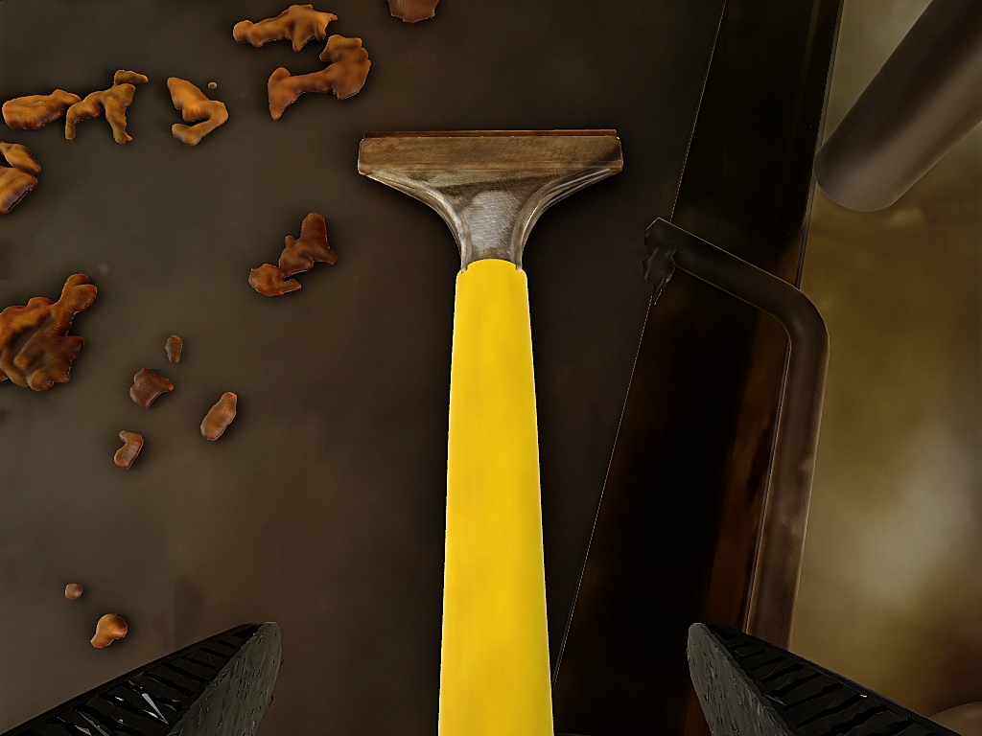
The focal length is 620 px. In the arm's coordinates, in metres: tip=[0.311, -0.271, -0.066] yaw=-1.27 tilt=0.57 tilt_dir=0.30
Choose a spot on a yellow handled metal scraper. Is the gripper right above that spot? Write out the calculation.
Yellow handled metal scraper: at (512, 179)
Spot straight below the gripper: (486, 602)
Error right in the picture ≈ 0.008 m
Error up in the picture ≈ 0.142 m
Picture right, in the arm's axes = (cos(yaw), sin(yaw)) = (cos(-1.27), sin(-1.27)) = (0.296, -0.955)
Picture up, in the arm's axes = (-sin(yaw), cos(yaw)) = (0.955, 0.296)
Move = error right × picture right + error up × picture up = 0.008 × (0.296, -0.955) + 0.142 × (0.955, 0.296) = (0.138, 0.034) m
Target = tip + move = (0.311, -0.271) + (0.138, 0.034) = (0.449, -0.237) m
Distance to move = √(0.138² + 0.034²) = 0.142 m
Lined up (within 0.02 m)? 0.142 ≥ 0.02, so no
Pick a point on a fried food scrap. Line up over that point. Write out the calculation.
Fried food scrap: at (48, 345)
Spot straight below the gripper: (486, 602)
Error right in the picture ≈ -0.148 m
Error up in the picture ≈ 0.079 m
Picture right, in the arm's axes = (cos(yaw), sin(yaw)) = (cos(-1.27), sin(-1.27)) = (0.296, -0.955)
Picture up, in the arm's axes = (-sin(yaw), cos(yaw)) = (0.955, 0.296)
Move = error right × picture right + error up × picture up = -0.148 × (0.296, -0.955) + 0.079 × (0.955, 0.296) = (0.032, 0.165) m
Target = tip + move = (0.311, -0.271) + (0.032, 0.165) = (0.343, -0.106) m
Distance to move = √(0.032² + 0.165²) = 0.168 m
Lined up already (within 0.02 m)? 0.168 ≥ 0.02, so no
